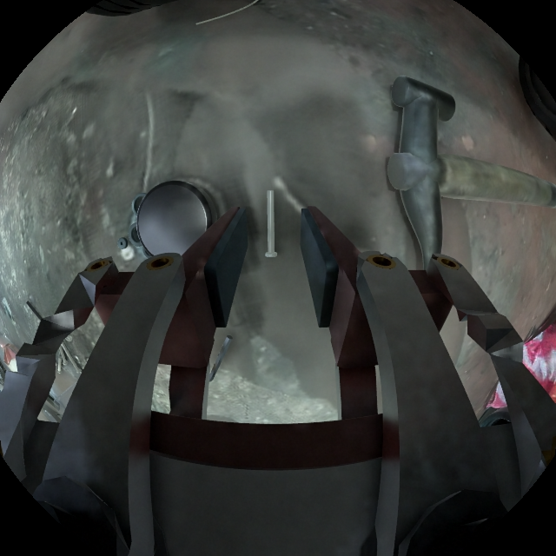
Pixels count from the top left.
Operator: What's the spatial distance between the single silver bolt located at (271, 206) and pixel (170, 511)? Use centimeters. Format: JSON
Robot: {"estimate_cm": 12.5}
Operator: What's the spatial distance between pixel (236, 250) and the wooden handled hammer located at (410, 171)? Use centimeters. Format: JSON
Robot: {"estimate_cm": 9.7}
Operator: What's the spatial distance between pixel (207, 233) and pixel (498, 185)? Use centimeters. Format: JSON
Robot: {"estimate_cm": 17.8}
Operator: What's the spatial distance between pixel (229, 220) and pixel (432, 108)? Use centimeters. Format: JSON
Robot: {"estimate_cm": 13.2}
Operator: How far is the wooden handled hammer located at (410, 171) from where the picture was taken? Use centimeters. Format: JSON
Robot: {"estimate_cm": 9.5}
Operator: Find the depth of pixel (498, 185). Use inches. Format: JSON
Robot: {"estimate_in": 3.6}
